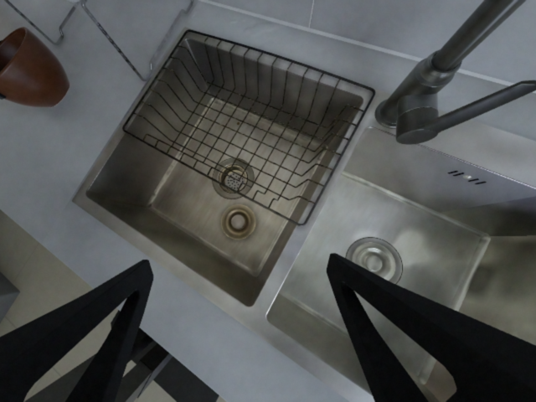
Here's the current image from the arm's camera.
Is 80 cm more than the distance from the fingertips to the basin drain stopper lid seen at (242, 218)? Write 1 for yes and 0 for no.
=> 1
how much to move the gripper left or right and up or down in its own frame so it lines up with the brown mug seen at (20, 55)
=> left 28.0 cm and up 14.0 cm
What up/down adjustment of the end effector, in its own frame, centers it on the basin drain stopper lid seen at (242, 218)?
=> down 16.4 cm
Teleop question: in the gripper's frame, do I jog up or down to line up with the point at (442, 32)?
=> up
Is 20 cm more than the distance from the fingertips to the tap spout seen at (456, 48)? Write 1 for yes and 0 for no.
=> 0
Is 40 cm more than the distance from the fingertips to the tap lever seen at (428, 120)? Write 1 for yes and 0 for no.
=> 1
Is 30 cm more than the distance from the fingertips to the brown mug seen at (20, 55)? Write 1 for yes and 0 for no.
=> 0
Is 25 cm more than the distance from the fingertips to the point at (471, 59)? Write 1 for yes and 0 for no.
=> 0
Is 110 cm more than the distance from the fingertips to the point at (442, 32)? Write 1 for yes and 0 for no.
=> 1
